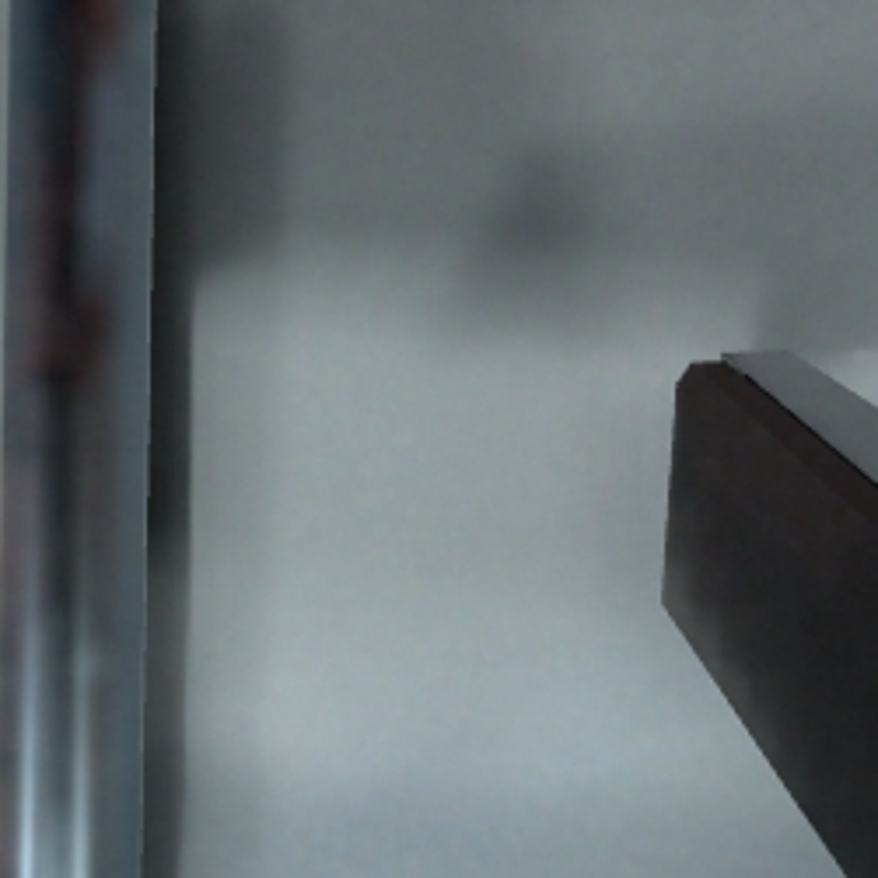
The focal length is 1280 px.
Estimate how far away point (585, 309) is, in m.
0.108
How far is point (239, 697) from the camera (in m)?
0.112
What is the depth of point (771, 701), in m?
0.066
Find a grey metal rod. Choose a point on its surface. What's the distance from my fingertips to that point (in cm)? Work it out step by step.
Where the fingertips would meet: pixel (225, 496), depth: about 7.9 cm
Grey metal rod: pixel (92, 134), depth: about 10.3 cm
Ahead = object depth - fingertip depth = 10.3 - 7.9 = 2.4 cm
Right of the fingertips: about -1.2 cm
Down from the fingertips: about -3.0 cm
Distance = sqrt(ahead^2 + right^2 + down^2) = sqrt(2.4^2 + (-1.2)^2 + (-3.0)^2) = 4.0 cm
